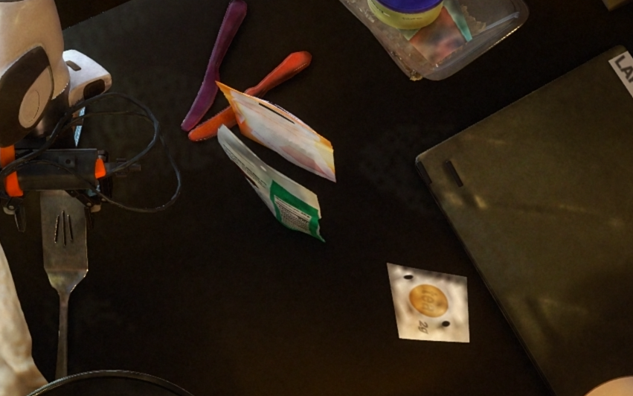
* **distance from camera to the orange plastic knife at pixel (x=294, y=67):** 6 feet
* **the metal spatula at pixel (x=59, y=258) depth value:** 6 feet
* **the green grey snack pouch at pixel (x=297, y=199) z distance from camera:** 5 feet
